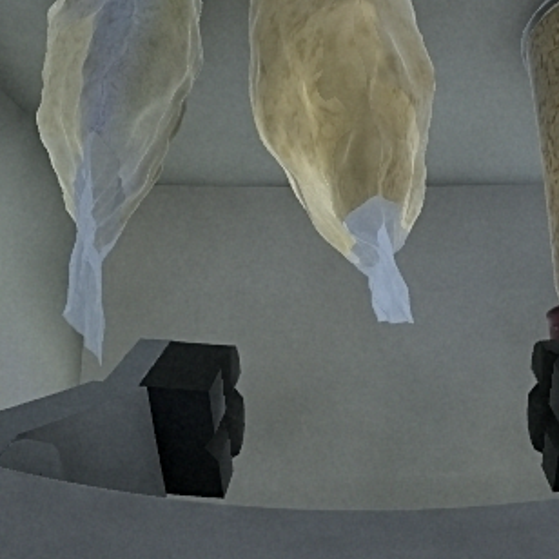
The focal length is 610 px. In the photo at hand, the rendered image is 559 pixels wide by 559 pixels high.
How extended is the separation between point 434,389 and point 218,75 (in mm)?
267

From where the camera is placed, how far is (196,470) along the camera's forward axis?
8.2cm

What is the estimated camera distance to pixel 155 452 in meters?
0.08

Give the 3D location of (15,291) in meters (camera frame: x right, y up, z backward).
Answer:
(-0.167, -0.015, -0.368)

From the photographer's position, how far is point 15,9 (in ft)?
0.82

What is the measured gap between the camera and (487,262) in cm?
44.6

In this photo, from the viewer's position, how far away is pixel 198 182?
474 millimetres

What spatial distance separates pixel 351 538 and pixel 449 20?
25.4 cm

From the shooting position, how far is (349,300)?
0.45 m

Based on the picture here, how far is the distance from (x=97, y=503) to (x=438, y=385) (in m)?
0.41

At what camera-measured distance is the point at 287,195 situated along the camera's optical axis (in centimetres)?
47.4

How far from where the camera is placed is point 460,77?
0.964 ft

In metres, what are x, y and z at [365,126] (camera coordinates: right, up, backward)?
(0.018, 0.032, -0.126)

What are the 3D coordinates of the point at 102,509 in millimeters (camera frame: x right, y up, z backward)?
(-13, -17, -42)

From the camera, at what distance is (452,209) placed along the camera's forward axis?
17.97 inches

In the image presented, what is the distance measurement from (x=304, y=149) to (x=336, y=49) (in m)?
0.04
